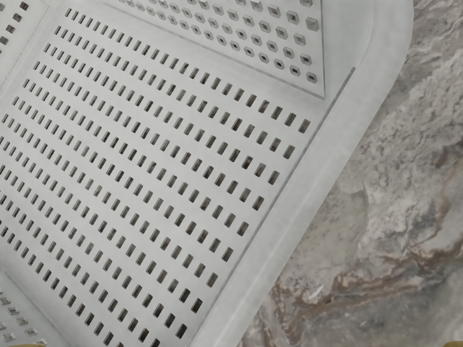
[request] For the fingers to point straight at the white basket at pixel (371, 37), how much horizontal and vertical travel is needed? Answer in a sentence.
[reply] The move is 0.039 meters to the right and 0.049 meters up.
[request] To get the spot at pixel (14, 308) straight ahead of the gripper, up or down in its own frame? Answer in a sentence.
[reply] In the gripper frame, the vertical direction toward the spot at pixel (14, 308) is down.
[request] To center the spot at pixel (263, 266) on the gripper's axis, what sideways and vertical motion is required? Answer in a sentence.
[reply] In gripper coordinates, pointing the fingers straight at the spot at pixel (263, 266) calls for a shift of 0.007 meters to the right and 0.010 meters down.
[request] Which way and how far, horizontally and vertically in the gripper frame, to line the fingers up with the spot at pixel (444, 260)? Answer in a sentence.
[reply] In the tool frame, pointing the fingers straight at the spot at pixel (444, 260) calls for a shift of 0.093 meters to the right and 0.054 meters down.
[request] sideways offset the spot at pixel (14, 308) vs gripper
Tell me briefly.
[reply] About 0.137 meters to the left.
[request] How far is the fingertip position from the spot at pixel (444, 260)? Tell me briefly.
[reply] Around 0.156 meters, I'd say.
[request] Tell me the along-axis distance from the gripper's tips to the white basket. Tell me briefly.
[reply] 0.078 meters along the approach axis.
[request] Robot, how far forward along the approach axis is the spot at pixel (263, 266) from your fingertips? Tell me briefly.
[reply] Close to 0.046 meters.
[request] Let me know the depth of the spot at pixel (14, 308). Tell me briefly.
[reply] Maybe 0.296 meters.
